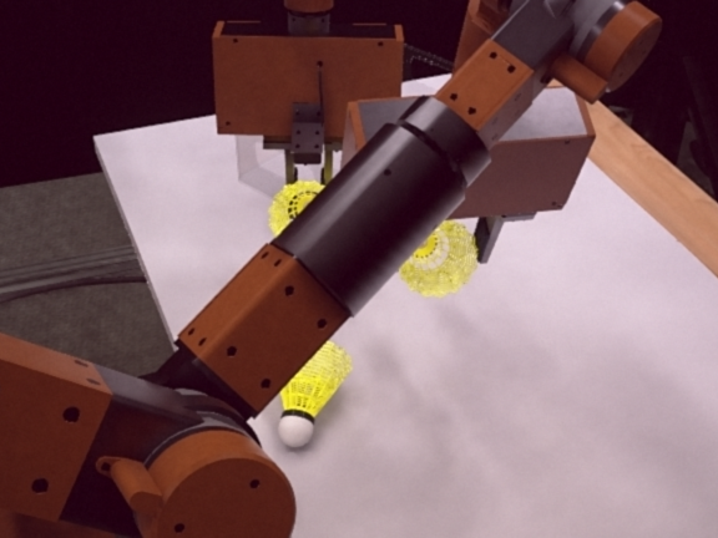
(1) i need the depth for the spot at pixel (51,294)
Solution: The scene depth at the spot at pixel (51,294) is 196.0 cm.
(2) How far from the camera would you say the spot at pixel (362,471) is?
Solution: The camera is separated from the spot at pixel (362,471) by 82.6 cm.
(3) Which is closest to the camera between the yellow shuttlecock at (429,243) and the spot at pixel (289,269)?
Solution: Looking at the yellow shuttlecock at (429,243) and the spot at pixel (289,269), the camera sits closer to the spot at pixel (289,269).
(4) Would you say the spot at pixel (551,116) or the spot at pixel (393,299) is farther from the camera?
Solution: Of the spot at pixel (551,116) and the spot at pixel (393,299), the more distant from the viewpoint is the spot at pixel (393,299).
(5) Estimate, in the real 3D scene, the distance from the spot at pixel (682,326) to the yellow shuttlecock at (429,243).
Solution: The Euclidean distance from the spot at pixel (682,326) to the yellow shuttlecock at (429,243) measures 25.0 cm.
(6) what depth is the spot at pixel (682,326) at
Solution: The image puts the spot at pixel (682,326) at a depth of 96.3 cm.
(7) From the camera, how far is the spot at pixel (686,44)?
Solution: The camera is separated from the spot at pixel (686,44) by 207.2 cm.
